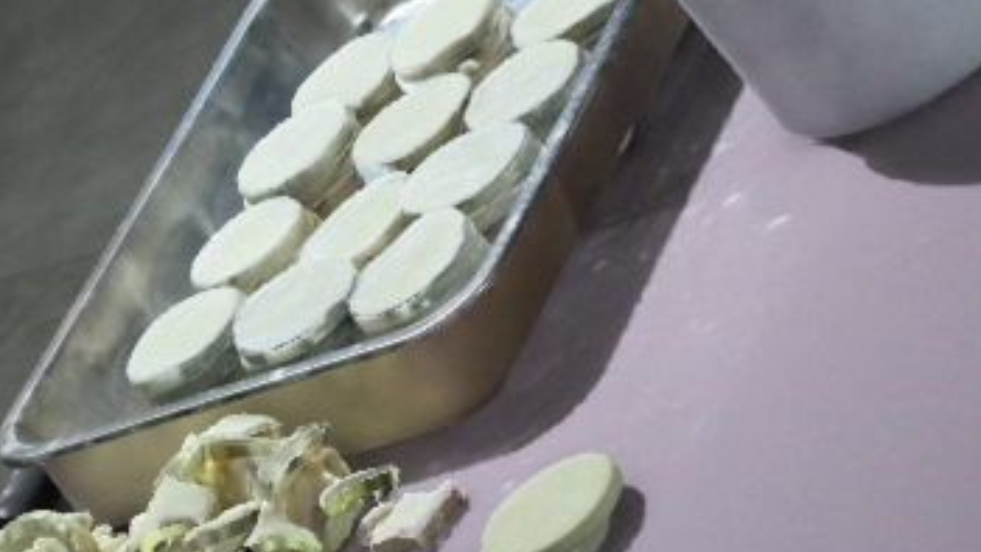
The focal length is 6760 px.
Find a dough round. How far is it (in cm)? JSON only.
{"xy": [292, 320], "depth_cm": 336.8}
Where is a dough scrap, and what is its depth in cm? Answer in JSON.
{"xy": [186, 508], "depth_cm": 329.6}
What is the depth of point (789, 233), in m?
3.289
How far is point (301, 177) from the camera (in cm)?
350.5
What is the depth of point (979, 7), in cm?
329.6
